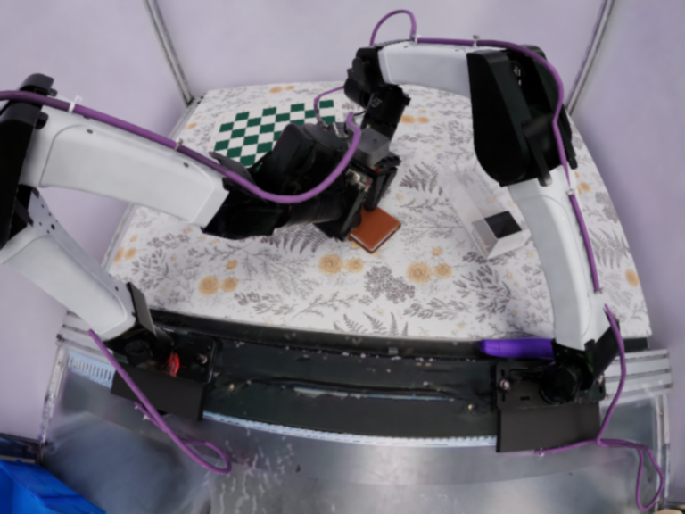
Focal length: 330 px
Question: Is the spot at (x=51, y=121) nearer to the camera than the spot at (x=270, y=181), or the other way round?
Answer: The spot at (x=51, y=121)

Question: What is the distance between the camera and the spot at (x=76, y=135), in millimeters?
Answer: Around 164 mm

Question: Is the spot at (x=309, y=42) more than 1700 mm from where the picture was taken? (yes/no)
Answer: No

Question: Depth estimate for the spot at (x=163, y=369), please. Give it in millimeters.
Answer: Around 439 mm

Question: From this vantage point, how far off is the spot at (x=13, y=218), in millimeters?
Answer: Around 157 mm

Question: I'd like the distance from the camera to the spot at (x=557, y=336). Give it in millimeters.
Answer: Around 315 mm

